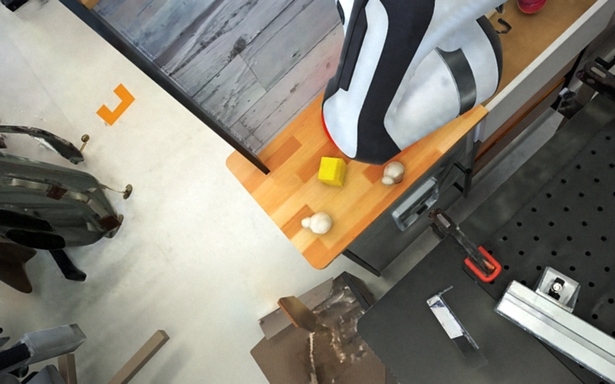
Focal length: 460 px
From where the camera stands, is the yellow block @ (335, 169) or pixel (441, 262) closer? Pixel (441, 262)
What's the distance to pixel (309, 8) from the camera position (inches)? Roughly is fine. About 27 inches
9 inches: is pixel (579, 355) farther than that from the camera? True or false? True
